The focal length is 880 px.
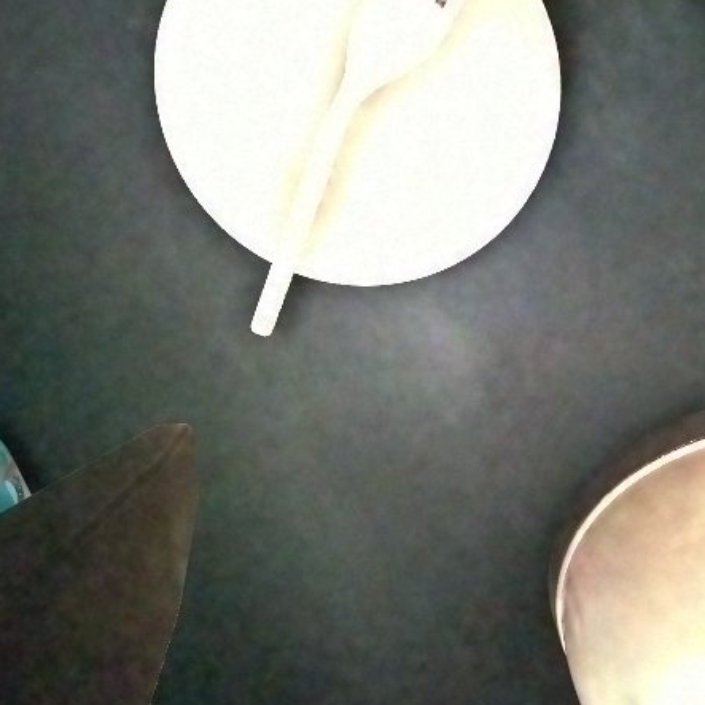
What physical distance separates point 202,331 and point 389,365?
5.4cm

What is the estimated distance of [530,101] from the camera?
0.199 m

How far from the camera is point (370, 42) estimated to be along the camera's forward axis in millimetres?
198

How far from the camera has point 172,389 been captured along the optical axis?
0.264m

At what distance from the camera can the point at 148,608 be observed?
92mm

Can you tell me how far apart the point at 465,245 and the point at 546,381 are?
0.048 m

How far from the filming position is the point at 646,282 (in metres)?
0.223

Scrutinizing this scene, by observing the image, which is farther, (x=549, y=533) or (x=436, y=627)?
(x=436, y=627)

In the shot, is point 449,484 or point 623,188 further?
point 449,484

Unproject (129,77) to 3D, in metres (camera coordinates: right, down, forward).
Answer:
(-0.057, -0.070, 0.221)

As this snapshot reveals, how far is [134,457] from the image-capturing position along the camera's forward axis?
0.313ft

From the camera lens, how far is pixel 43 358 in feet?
0.877

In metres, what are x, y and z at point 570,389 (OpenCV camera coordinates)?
(0.060, 0.010, 0.241)

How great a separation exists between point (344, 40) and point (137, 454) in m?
0.140

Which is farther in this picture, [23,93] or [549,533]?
[549,533]

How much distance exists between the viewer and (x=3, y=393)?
0.276 metres

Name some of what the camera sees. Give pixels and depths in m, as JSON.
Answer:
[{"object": "toy fork", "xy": [385, 38], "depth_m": 0.197}]

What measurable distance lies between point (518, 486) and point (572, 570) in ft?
0.088
